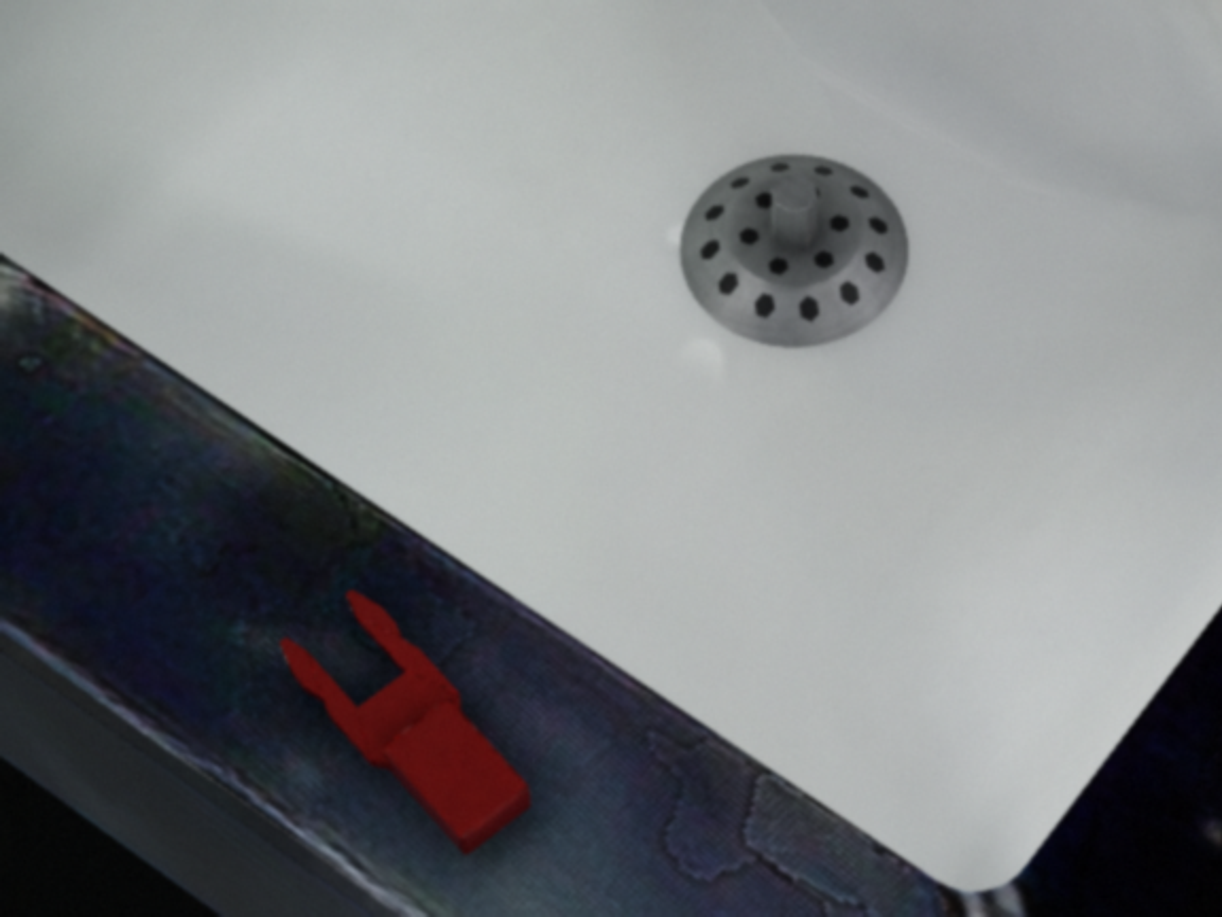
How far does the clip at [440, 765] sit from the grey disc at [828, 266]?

~31.1 centimetres

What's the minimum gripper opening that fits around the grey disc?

~7.5 centimetres

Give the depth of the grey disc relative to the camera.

~116.6 centimetres

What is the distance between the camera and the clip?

~90.6 centimetres

